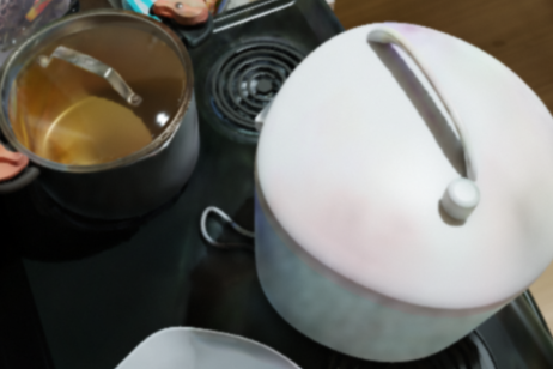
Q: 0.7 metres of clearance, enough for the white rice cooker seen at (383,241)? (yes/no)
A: Yes.
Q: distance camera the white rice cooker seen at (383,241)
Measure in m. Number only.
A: 0.455
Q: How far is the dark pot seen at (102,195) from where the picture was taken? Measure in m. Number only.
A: 0.674
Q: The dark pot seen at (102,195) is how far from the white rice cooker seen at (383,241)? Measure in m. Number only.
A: 0.345
